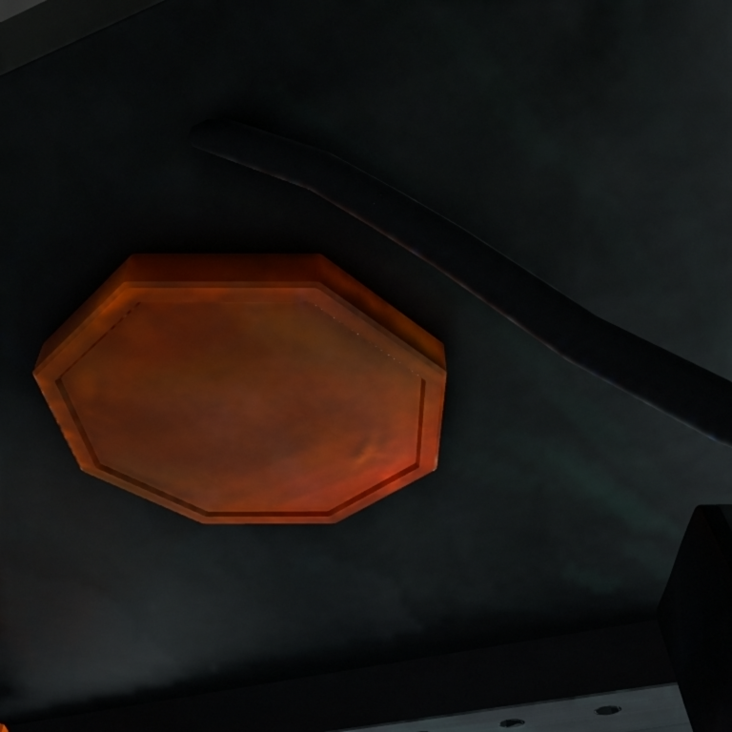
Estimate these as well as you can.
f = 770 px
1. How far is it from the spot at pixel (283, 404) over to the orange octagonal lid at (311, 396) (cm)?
about 0.5 centimetres
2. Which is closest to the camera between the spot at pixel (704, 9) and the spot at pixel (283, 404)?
the spot at pixel (704, 9)
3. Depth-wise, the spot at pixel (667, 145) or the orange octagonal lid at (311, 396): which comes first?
the spot at pixel (667, 145)
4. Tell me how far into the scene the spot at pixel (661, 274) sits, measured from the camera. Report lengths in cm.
about 11.3 centimetres
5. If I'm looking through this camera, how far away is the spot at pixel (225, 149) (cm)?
about 9.2 centimetres
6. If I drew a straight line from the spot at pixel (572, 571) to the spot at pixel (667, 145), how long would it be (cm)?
about 11.5 centimetres
